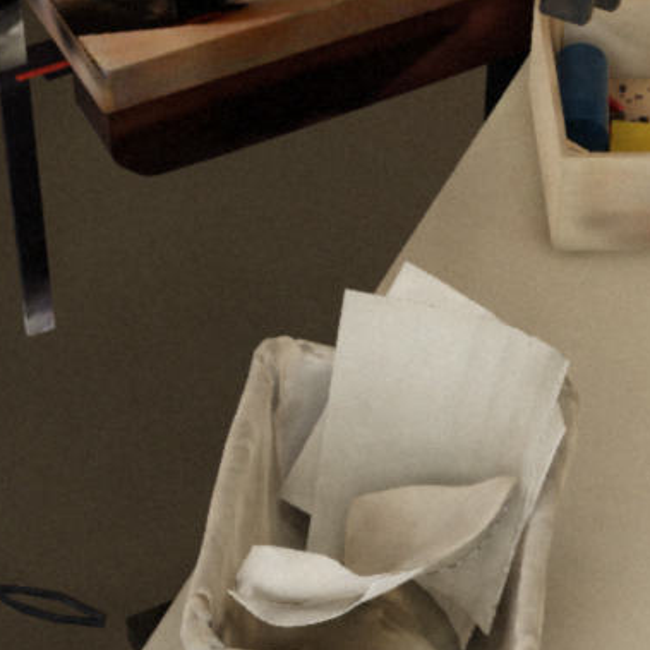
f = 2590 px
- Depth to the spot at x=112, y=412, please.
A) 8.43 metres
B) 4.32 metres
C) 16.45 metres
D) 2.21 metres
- D)
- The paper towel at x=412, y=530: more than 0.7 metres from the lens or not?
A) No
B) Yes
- B)
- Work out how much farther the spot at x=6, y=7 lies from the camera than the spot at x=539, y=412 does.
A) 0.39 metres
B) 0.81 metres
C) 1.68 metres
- A)
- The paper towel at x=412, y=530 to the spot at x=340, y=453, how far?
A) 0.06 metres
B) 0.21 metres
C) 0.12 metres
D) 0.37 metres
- A)
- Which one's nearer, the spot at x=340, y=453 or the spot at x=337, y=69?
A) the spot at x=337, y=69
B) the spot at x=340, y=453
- B)
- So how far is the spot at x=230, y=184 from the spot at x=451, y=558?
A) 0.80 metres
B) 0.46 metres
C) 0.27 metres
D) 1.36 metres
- D)
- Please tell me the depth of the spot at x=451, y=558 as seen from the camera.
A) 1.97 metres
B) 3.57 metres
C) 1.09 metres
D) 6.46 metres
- C)
